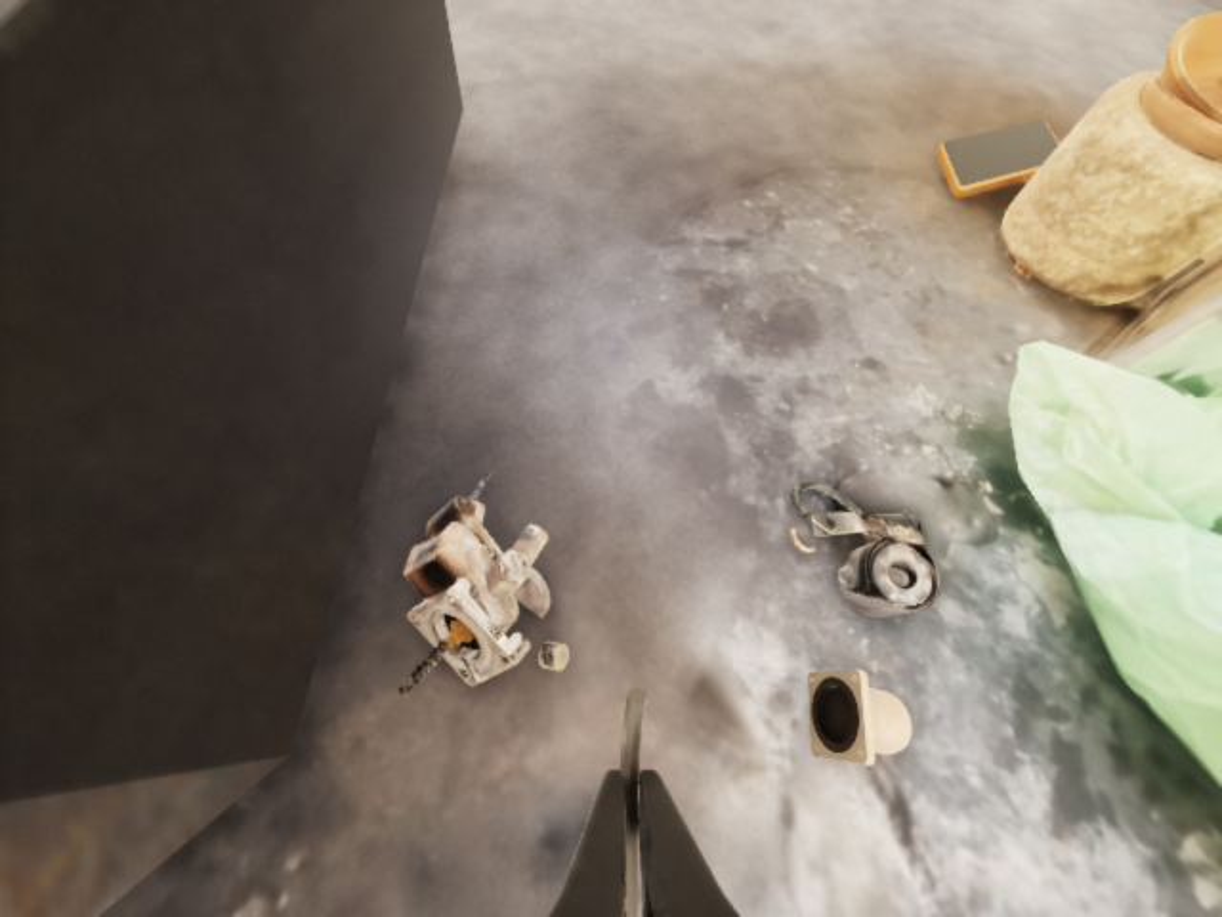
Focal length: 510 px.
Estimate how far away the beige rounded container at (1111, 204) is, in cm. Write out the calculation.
Actual size ≈ 14.0 cm
Edge pixels: (1066, 137), (1163, 280)
Size in the image = √((1163 − 1066)² + (280 − 137)²) = 173 px
Depth = focal length × actual size ÷ size in the image = 510 × 14.0 ÷ 173 = 41.3 cm
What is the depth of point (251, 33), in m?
0.172
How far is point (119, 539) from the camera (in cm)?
13.4
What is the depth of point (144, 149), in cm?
13.5
